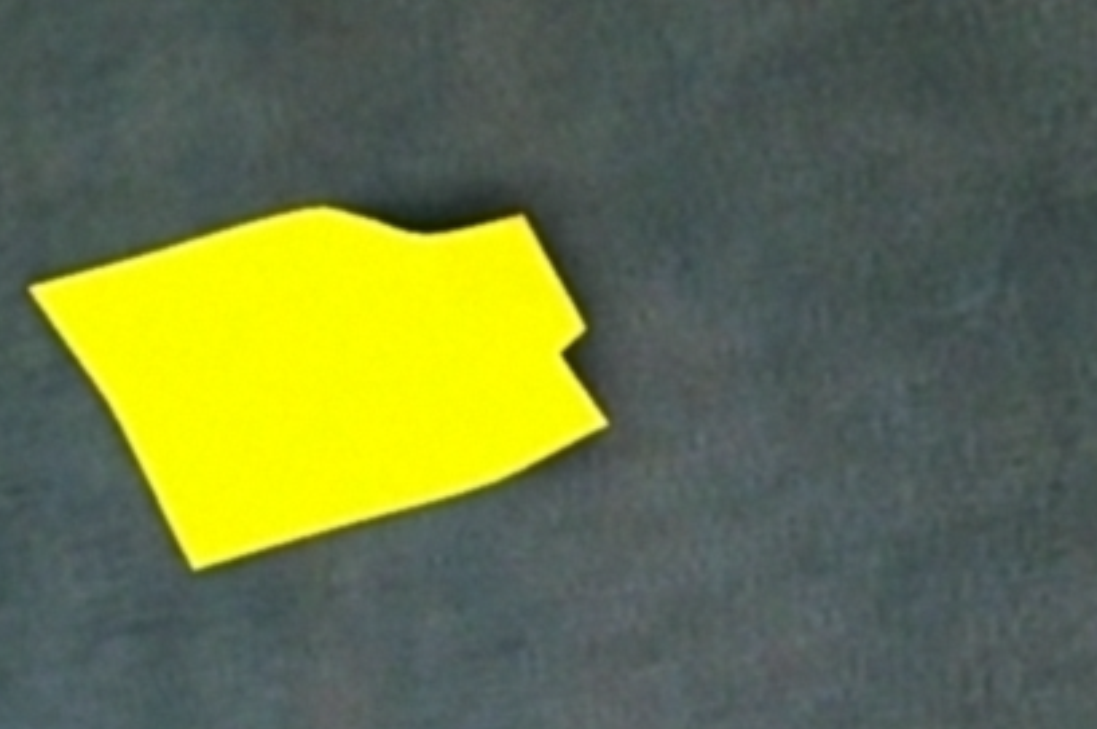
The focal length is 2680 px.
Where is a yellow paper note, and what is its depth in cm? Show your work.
Position in the image: (406, 400)
Edges: (121, 425), (568, 296)
Span in the image = √((568 − 121)² + (425 − 296)²) = 465 px
Physical span ≈ 6.7 cm
Depth = focal length × physical span / span in the image = 2680 × 6.7 / 465 = 38.6 cm
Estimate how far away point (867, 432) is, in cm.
38.4
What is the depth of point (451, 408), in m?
0.38
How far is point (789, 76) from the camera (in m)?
0.36
